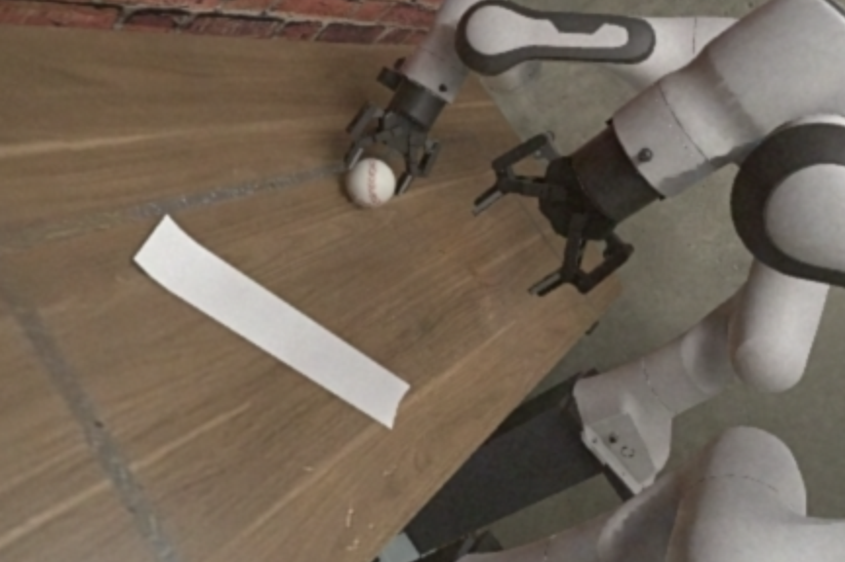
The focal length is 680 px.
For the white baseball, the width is seven centimetres.
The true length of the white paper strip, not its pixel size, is thirty-six centimetres.
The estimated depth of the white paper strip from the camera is seventy-seven centimetres.
